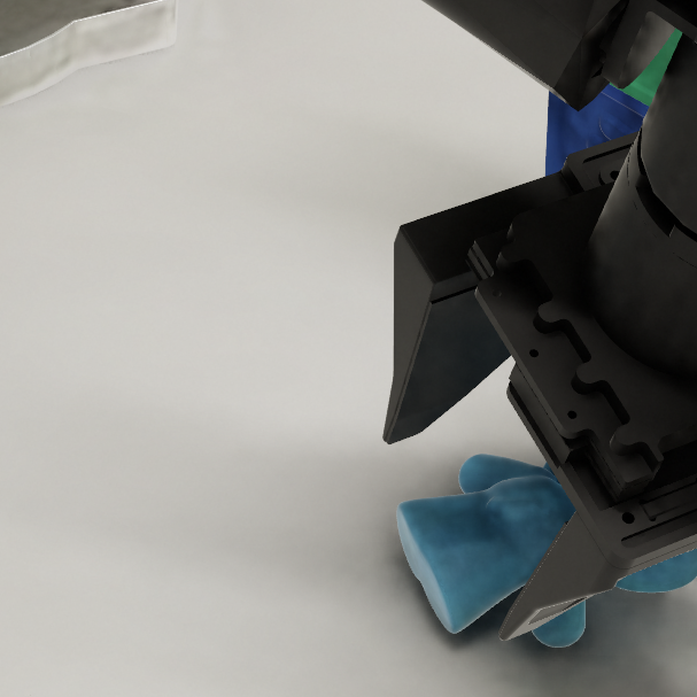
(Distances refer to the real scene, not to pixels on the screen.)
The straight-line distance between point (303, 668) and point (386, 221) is 20.5 centimeters.
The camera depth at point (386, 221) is 102.7 centimeters.
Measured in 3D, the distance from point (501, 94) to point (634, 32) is 36.8 centimeters.
